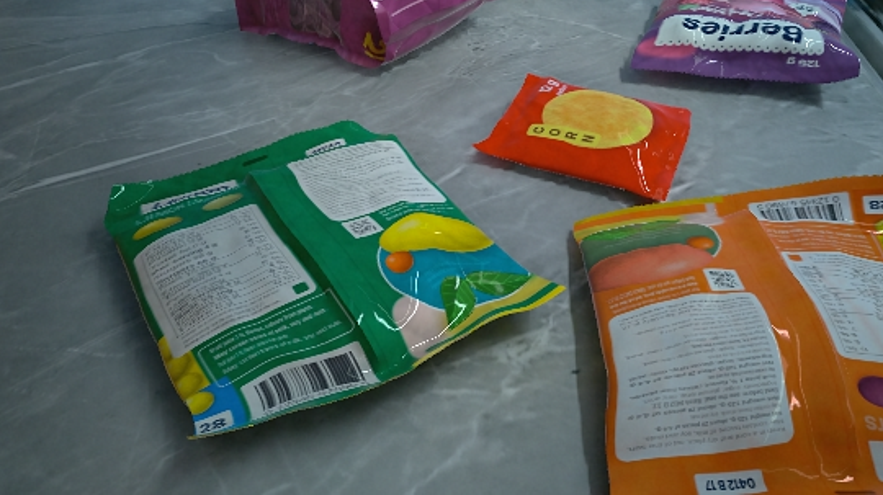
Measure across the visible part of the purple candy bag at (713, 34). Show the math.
Real size ≈ 13.1 cm
Edges: (644, 34), (840, 34)
Apparent size = 840 - 644 = 196 px
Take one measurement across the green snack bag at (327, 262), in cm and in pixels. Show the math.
Real size ≈ 12.7 cm
Edges: (144, 316), (470, 221)
Apparent size = √((470 - 144)² + (316 - 221)²) = 340 px
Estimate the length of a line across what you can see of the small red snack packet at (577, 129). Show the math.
Real size ≈ 9.9 cm
Edges: (505, 111), (680, 156)
Apparent size = √((680 - 505)² + (156 - 111)²) = 181 px
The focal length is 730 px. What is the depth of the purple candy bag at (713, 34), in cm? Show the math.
Distance = focal length × real size / apparent size = 730 × 13.1 / 196 = 48.8 cm
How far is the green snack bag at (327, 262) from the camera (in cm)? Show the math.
Distance = focal length × real size / apparent size = 730 × 12.7 / 340 = 27.3 cm
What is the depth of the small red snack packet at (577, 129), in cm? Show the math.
Distance = focal length × real size / apparent size = 730 × 9.9 / 181 = 39.9 cm
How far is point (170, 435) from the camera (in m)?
0.238
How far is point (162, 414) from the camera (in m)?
0.245
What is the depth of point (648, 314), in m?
0.261
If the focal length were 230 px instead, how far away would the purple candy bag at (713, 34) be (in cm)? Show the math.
Distance = focal length × real size / apparent size = 230 × 13.1 / 196 = 15.4 cm
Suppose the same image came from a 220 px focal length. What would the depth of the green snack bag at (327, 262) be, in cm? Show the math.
Distance = focal length × real size / apparent size = 220 × 12.7 / 340 = 8.2 cm
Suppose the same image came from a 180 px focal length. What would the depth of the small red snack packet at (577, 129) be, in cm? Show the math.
Distance = focal length × real size / apparent size = 180 × 9.9 / 181 = 9.8 cm
